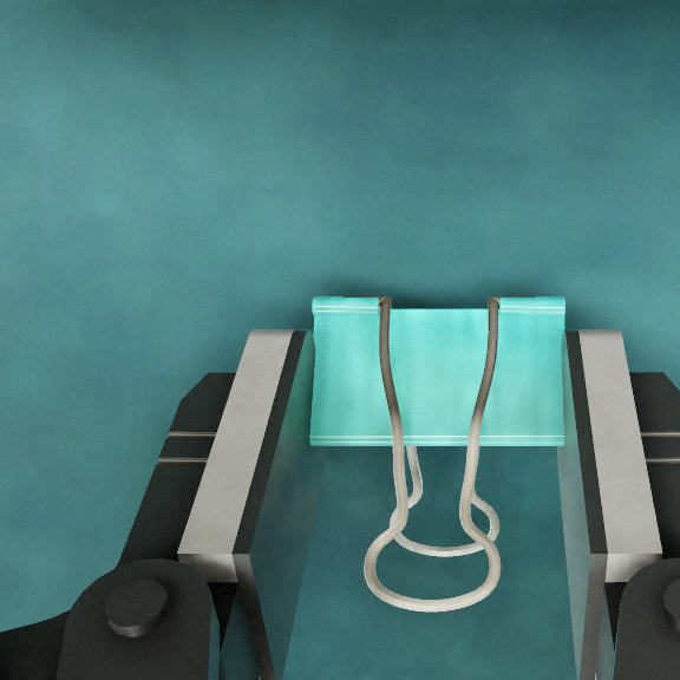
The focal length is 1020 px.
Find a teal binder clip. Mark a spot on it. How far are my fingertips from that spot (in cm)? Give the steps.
Where the fingertips would meet: pixel (438, 419), depth: about 12.4 cm
Teal binder clip: pixel (490, 365), depth: about 12.3 cm
Forward = object depth - fingertip depth = 12.3 - 12.4 = -0.1 cm
Right of the fingertips: about 0.6 cm
Down from the fingertips: about -0.7 cm
Distance = sqrt(forward^2 + right^2 + down^2) = sqrt((-0.1)^2 + 0.6^2 + (-0.7)^2) = 0.9 cm
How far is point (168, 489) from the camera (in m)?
0.10
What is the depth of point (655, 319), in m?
0.15
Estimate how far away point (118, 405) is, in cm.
15.2
